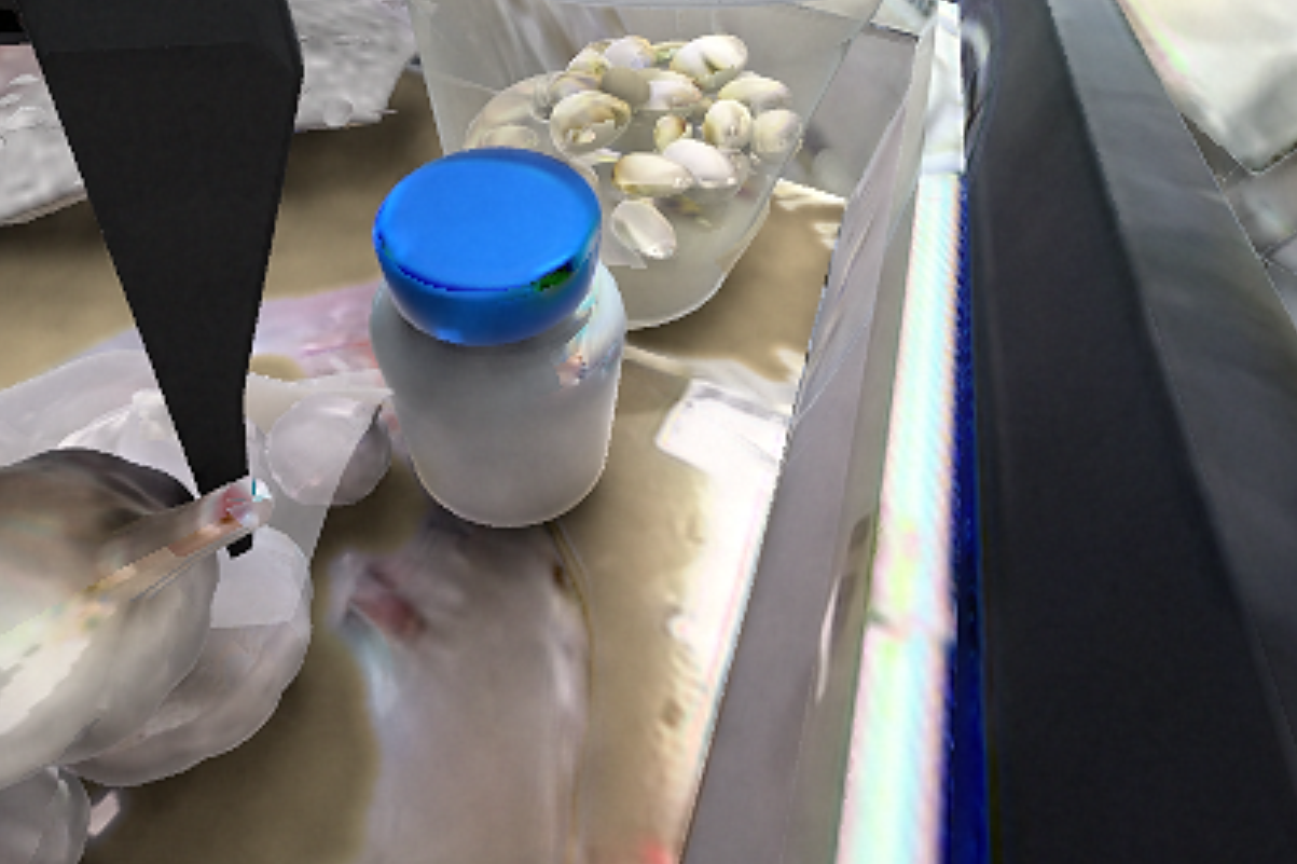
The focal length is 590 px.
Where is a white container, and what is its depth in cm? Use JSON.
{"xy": [457, 406], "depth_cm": 12.7}
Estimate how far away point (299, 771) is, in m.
0.142
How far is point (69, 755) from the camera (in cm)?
7.4
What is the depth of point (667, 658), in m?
0.163
